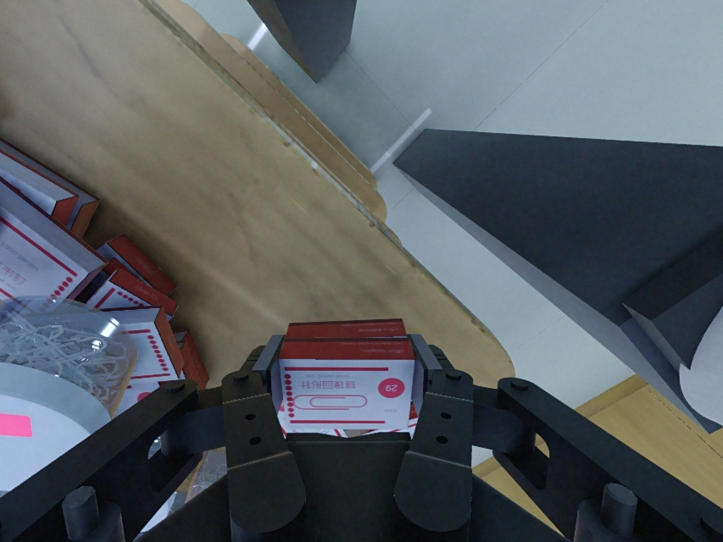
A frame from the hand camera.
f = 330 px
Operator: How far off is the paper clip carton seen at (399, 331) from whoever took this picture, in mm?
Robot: Looks like 145 mm.
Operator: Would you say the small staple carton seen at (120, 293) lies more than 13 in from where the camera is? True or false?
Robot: false
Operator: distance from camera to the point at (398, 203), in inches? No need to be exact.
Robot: Roughly 44 in.
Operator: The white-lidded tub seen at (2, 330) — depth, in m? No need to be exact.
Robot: 0.10 m, roughly.
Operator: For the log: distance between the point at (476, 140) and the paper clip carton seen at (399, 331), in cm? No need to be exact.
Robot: Roughly 59 cm in a straight line.
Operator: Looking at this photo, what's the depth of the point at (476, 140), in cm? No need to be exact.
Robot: 63 cm.
